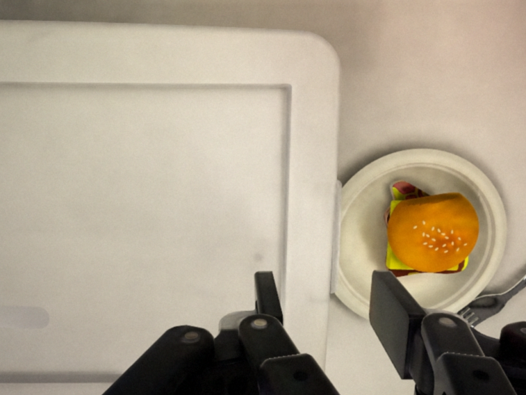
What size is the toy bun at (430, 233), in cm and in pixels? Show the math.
Physical size ≈ 6.7 cm
Opposite edges: (388, 241), (479, 226)
Size in the image = √((479 - 388)² + (241 - 226)²) = 92 px
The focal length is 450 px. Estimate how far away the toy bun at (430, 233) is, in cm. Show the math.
Distance from the camera = focal length · physical size / size in the image = 450 · 6.7 / 92 = 32.8 cm
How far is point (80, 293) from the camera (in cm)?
22.9
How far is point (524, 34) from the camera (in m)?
0.343
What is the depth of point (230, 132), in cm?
21.1
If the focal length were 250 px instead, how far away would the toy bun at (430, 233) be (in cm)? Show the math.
Distance from the camera = focal length · physical size / size in the image = 250 · 6.7 / 92 = 18.2 cm
